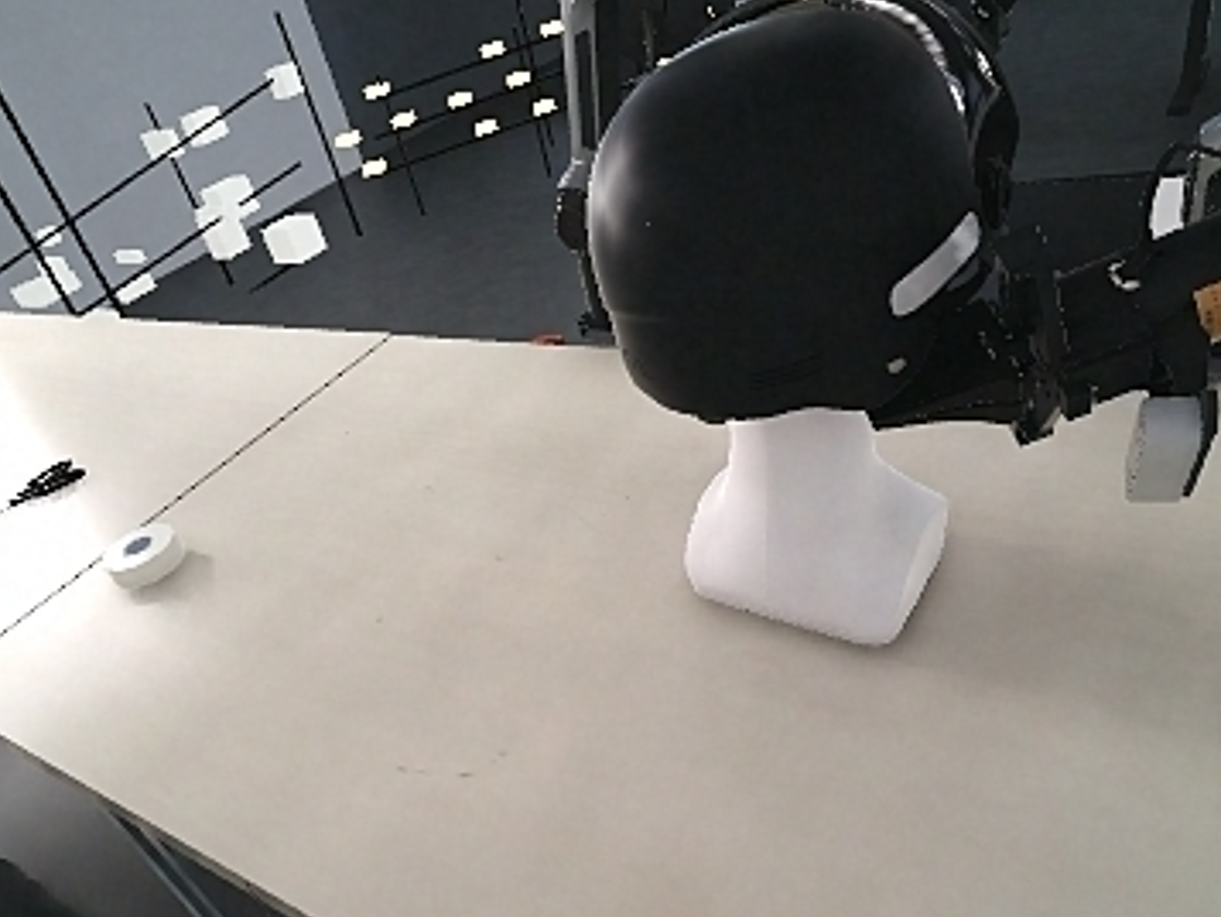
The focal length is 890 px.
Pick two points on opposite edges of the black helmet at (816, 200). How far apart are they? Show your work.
True size ≈ 21.3 cm
Edges: (589, 200), (1008, 200)
Size in the image = 1008 − 589 = 419 px
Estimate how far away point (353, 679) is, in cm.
69.3
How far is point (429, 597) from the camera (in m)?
0.754
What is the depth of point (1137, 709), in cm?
51.2
